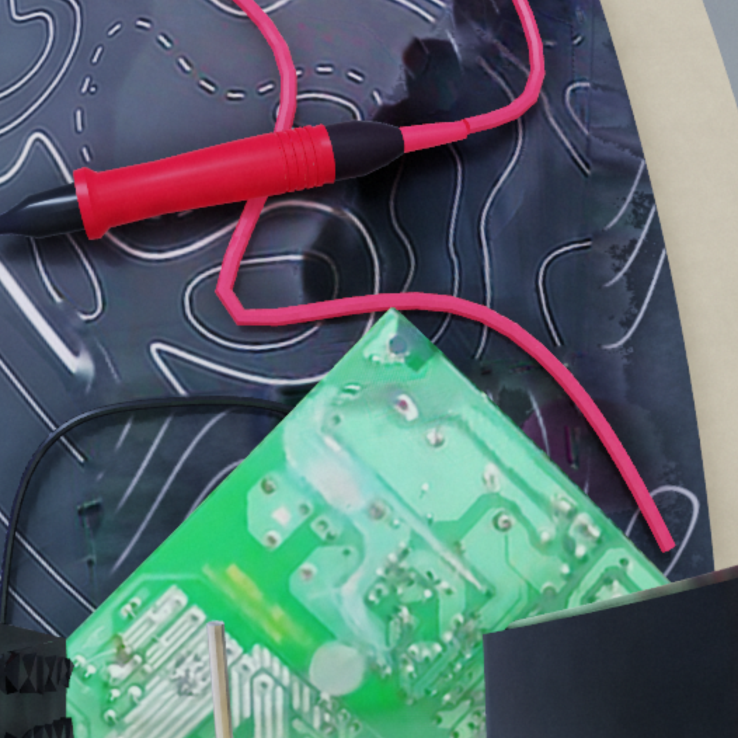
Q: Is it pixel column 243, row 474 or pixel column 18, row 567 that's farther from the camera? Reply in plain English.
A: Comparing how far pixel column 243, row 474 and pixel column 18, row 567 are from the camera, the farther is pixel column 18, row 567.
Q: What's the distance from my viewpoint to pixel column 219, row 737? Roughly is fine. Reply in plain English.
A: The camera is separated from pixel column 219, row 737 by 10 cm.
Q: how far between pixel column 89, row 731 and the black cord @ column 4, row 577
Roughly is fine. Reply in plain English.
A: Pixel column 89, row 731 and the black cord @ column 4, row 577 sit about 6 cm from each other.
